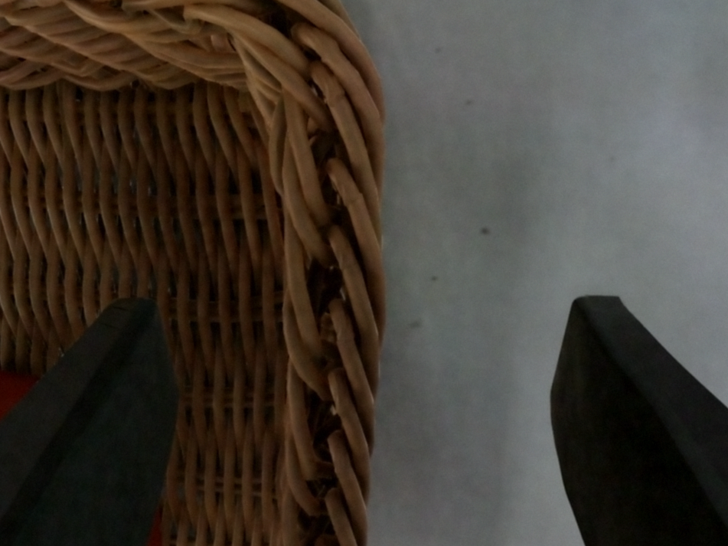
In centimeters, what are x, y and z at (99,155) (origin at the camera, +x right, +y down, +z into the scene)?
(-6.5, -2.9, 17.0)

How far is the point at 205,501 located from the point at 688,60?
0.159 m

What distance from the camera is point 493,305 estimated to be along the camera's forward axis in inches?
6.68

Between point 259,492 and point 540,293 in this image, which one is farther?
point 259,492

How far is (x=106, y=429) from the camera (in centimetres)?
7.6

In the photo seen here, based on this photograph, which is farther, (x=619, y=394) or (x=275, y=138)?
(x=275, y=138)

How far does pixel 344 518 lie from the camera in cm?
12.0

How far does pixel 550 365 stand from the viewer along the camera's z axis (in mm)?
170

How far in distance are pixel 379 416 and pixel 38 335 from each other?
0.313 ft

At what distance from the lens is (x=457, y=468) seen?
186 mm

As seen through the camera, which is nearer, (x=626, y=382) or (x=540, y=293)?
(x=626, y=382)

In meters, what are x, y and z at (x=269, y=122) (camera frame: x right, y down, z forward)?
(-0.017, -0.027, 0.123)

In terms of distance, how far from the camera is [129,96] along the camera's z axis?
0.164m

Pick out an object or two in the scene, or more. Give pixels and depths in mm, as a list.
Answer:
- brown wicker basket (195, 47): 137 mm

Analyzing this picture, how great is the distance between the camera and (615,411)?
0.266ft

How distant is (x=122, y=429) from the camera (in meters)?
0.081
